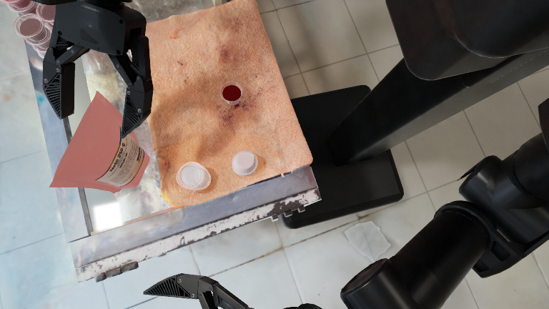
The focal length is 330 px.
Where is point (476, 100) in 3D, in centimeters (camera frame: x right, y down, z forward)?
(48.1, -12.8, 78.8)

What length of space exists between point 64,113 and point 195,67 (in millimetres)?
279

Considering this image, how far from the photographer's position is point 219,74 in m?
0.665

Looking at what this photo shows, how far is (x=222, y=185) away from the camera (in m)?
0.616

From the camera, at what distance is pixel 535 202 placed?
0.434 meters

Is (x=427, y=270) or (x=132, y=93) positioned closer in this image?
(x=427, y=270)

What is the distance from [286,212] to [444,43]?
374 millimetres

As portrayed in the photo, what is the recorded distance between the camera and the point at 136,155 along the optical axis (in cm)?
55.5

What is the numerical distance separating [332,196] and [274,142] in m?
0.851

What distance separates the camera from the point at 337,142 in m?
1.375

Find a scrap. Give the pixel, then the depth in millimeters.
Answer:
[360, 235], 1597 millimeters

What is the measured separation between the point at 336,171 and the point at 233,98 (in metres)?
0.914

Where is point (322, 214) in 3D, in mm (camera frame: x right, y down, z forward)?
(203, 254, 1412)

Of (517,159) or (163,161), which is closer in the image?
(517,159)

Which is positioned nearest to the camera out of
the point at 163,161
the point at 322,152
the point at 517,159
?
the point at 517,159

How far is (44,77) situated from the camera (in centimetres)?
41.7

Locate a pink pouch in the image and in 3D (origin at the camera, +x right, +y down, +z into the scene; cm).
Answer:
(95,163), at (-25.0, 1.2, 46.2)

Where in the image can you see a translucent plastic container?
[195, 179]

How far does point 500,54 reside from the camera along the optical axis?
0.331 metres

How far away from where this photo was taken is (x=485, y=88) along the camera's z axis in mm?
686
